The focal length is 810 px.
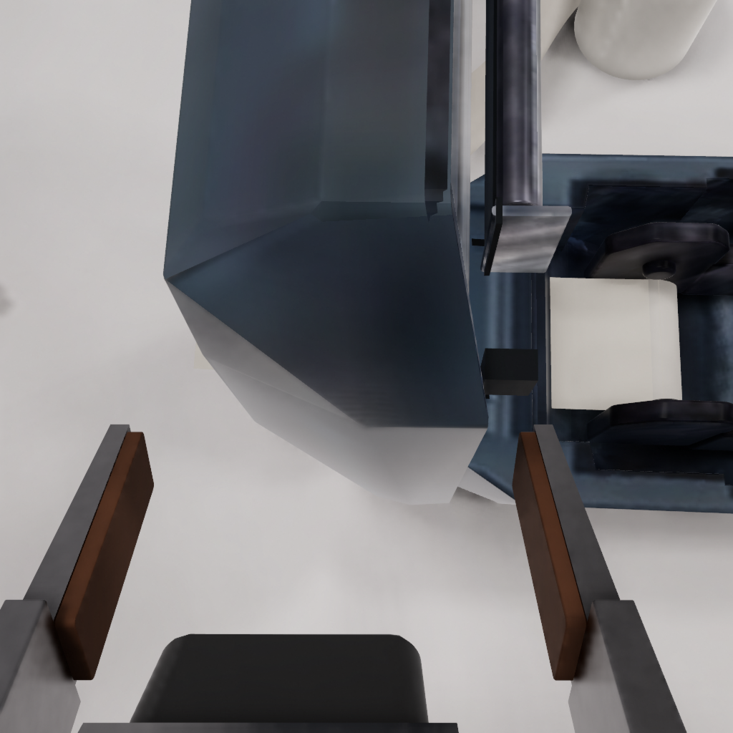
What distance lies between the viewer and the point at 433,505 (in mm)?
378

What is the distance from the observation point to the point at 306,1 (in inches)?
4.10

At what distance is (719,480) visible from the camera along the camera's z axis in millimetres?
291

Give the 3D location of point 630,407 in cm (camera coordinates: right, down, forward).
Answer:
(9.8, 1.5, 30.0)

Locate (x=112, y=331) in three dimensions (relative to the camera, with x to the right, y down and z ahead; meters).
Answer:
(-0.127, -0.018, 0.403)

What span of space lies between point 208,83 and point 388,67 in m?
0.028

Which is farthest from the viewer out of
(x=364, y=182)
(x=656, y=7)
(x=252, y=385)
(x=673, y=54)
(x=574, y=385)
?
(x=673, y=54)

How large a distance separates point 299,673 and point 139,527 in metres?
0.098

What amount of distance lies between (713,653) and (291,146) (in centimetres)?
34.4

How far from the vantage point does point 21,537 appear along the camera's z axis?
1.252 ft

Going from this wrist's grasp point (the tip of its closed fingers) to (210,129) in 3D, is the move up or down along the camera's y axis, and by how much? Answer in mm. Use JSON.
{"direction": "up", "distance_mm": 51}

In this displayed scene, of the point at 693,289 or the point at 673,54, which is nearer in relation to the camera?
the point at 693,289

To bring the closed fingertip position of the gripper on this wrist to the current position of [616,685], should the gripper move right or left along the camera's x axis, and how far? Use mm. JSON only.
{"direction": "right", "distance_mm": 40}

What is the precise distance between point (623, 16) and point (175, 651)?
393 mm

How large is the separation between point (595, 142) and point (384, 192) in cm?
35.7

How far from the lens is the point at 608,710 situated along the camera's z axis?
111 millimetres

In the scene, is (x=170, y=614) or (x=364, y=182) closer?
(x=364, y=182)

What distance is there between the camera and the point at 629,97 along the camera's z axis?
423mm

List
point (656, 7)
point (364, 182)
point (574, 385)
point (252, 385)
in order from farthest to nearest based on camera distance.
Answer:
point (656, 7) → point (574, 385) → point (252, 385) → point (364, 182)

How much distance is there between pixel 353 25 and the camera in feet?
0.329

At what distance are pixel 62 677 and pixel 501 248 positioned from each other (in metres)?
0.093

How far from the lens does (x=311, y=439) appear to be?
178 millimetres

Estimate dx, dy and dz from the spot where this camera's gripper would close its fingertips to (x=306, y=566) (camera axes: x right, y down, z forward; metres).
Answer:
(-0.021, 0.074, 0.210)

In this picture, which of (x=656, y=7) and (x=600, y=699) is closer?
(x=600, y=699)

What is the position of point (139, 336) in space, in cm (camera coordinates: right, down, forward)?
(-11.4, -1.5, 40.2)

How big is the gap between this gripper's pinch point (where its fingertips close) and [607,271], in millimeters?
215

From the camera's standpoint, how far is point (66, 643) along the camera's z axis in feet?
0.408
